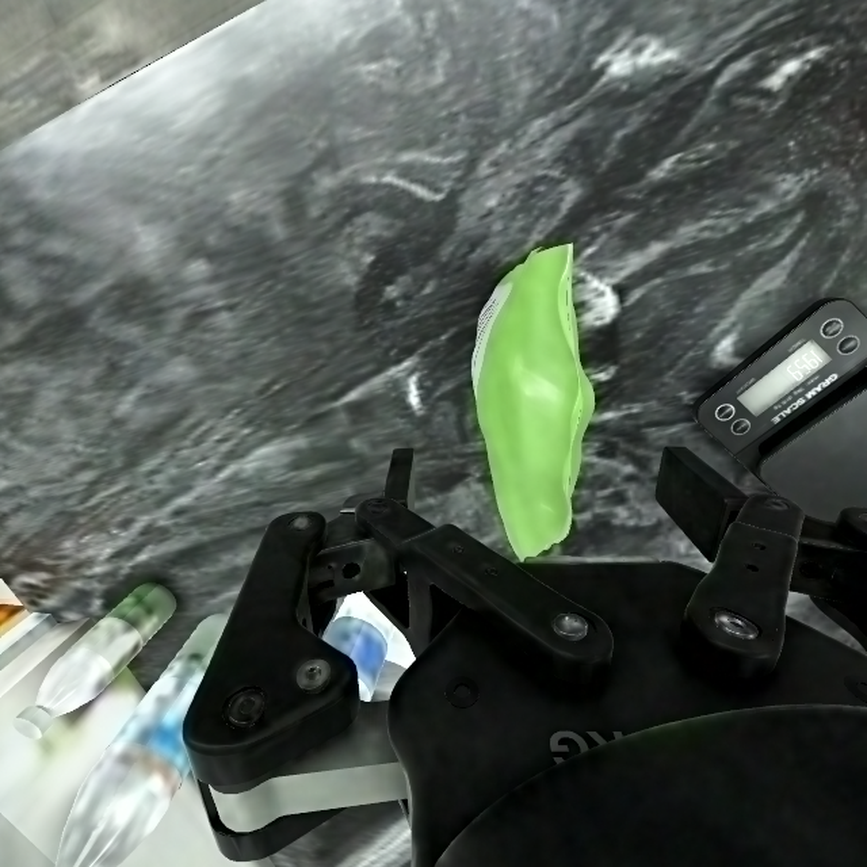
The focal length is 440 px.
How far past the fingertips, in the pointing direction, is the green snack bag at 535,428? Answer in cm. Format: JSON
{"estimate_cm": 3.8}
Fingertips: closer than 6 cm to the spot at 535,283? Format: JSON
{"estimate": false}
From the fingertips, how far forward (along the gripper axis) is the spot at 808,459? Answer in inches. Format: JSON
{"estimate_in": 6.6}
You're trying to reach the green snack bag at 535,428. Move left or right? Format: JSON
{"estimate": "right"}
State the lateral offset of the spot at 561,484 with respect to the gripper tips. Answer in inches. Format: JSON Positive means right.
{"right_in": 0.9}
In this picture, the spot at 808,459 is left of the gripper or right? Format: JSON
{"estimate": "right"}
